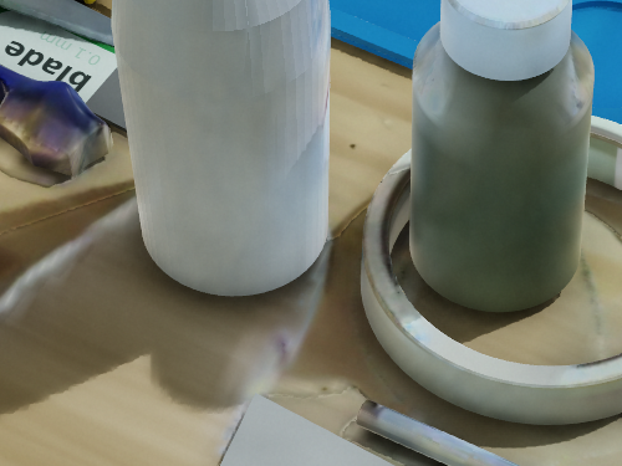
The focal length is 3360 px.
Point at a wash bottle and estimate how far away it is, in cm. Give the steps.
Location: (217, 60)
Edge pixels: (119, 82), (329, 76)
Apparent size = √((329 - 119)² + (82 - 76)²) = 210 px
Actual size ≈ 5.7 cm
Depth = focal length × actual size / apparent size = 3360 × 5.7 / 210 = 91.2 cm
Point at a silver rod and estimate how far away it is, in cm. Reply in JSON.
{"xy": [371, 414], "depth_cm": 92.5}
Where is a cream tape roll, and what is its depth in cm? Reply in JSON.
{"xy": [587, 385], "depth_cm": 91.3}
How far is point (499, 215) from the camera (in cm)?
91.9
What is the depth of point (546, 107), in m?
0.895
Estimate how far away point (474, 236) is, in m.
0.928
